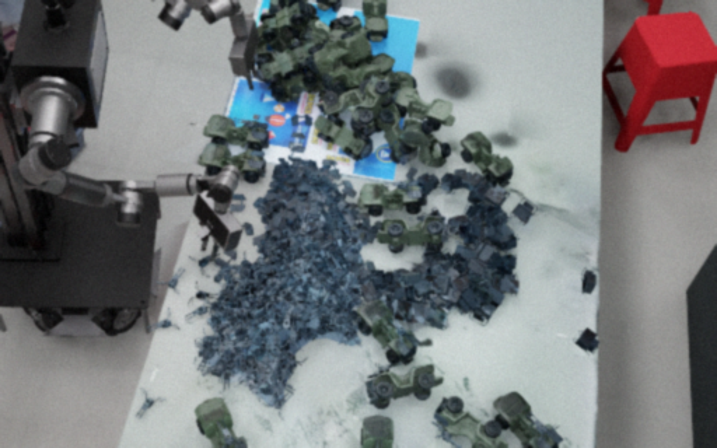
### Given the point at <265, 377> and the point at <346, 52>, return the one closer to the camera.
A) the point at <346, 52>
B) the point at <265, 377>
B

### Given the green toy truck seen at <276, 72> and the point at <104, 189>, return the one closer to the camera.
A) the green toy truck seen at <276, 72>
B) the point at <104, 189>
B

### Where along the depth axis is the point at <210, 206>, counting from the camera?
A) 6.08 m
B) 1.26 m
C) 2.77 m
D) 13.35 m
C

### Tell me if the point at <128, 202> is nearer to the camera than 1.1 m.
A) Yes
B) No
B

